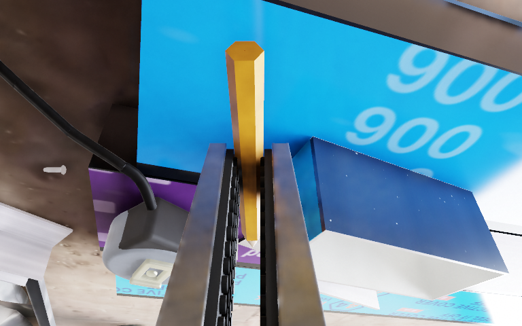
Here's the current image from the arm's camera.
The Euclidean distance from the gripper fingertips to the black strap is four inches.
